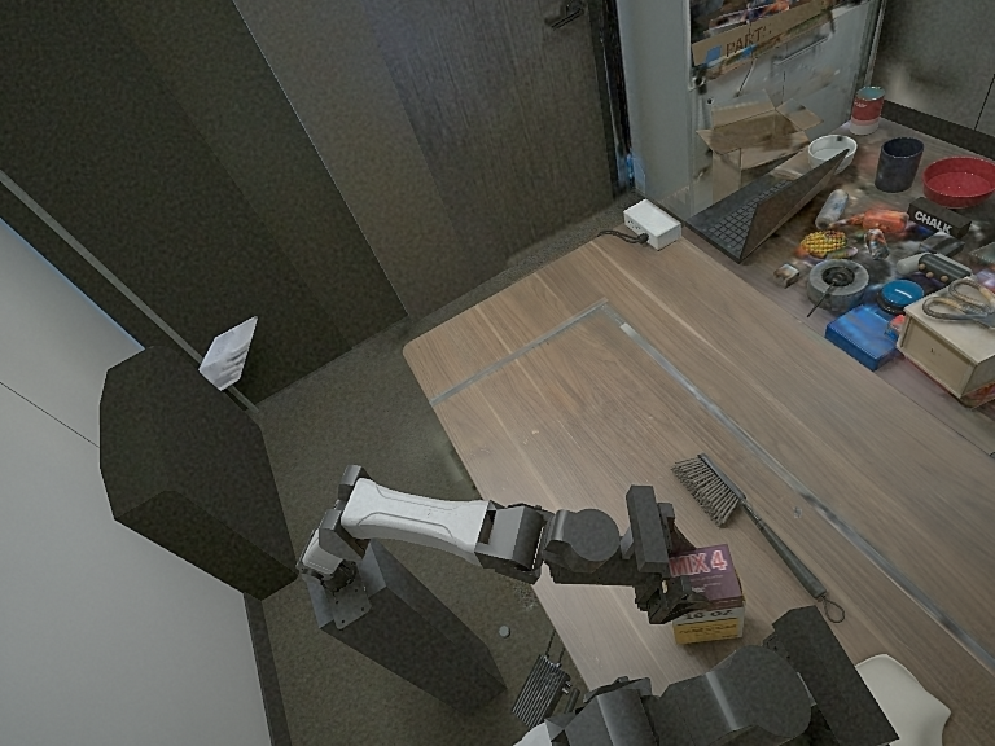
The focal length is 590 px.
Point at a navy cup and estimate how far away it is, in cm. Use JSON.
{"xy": [894, 175], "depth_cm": 142.3}
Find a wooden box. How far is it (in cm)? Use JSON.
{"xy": [951, 346], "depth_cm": 100.5}
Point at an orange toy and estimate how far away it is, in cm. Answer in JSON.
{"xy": [869, 219], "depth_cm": 137.7}
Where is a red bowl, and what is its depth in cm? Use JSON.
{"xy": [947, 192], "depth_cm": 140.8}
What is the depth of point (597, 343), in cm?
131.6
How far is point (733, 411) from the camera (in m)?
1.121
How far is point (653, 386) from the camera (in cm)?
120.5
